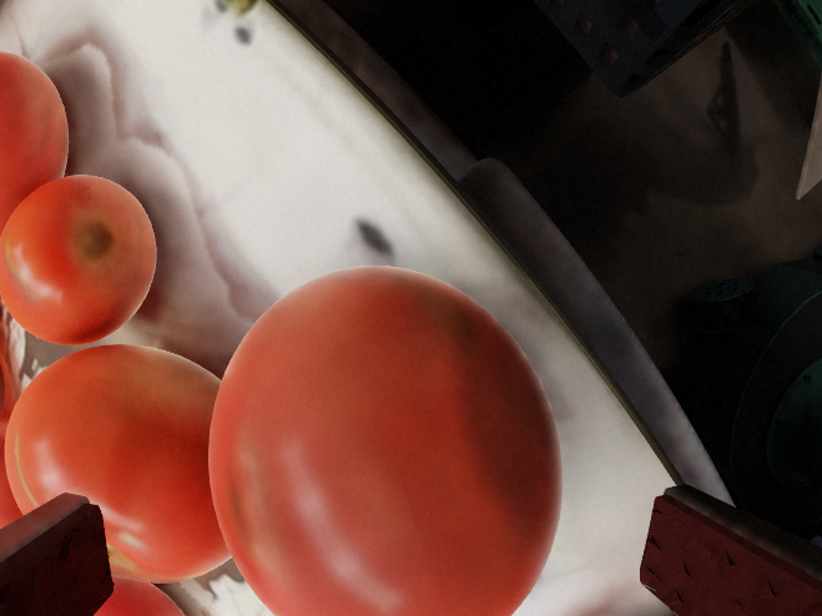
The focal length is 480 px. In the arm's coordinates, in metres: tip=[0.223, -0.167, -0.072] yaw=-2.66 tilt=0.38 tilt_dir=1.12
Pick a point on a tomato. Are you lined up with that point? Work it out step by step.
Tomato: at (349, 481)
Going straight down, the gripper lands at: (399, 536)
Offset right in the image ≈ -0.009 m
Offset up in the image ≈ 0.008 m
Image right, in the arm's axes = (cos(yaw), sin(yaw)) = (cos(-2.66), sin(-2.66)) = (-0.886, -0.463)
Image up, in the arm's axes = (-sin(yaw), cos(yaw)) = (0.463, -0.886)
Move = offset right * image right + offset up * image up = -0.009 * (-0.886, -0.463) + 0.008 * (0.463, -0.886) = (0.012, -0.003) m
Target = tip + move = (0.223, -0.167) + (0.012, -0.003) = (0.235, -0.170) m
Distance to move = sqrt(0.012^2 + (-0.003)^2) = 0.012 m
Lined up (within 0.02 m)? 0.012 < 0.02, so yes
